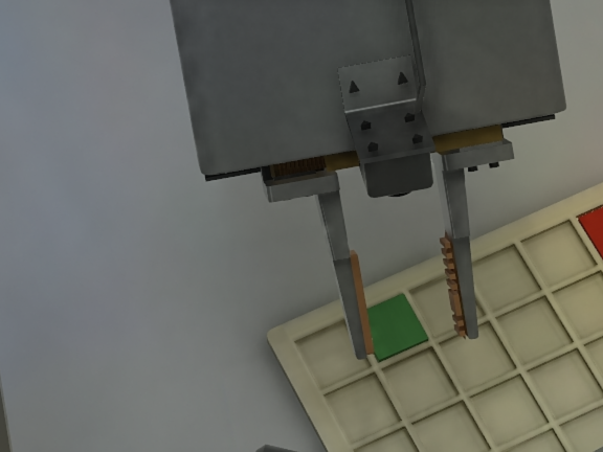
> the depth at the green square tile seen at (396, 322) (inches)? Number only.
42.2
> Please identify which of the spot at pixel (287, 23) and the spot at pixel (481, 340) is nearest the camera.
spot at pixel (287, 23)
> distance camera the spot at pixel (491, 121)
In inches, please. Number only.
35.0
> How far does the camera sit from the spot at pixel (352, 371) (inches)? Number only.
41.9
